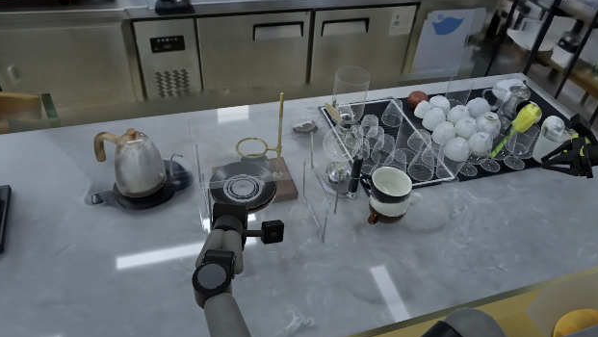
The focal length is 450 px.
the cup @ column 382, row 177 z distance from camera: 1.2 m
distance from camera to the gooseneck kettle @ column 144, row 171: 1.1 m
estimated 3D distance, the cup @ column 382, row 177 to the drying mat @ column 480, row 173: 0.4 m
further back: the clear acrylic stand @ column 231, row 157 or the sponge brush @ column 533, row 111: the sponge brush
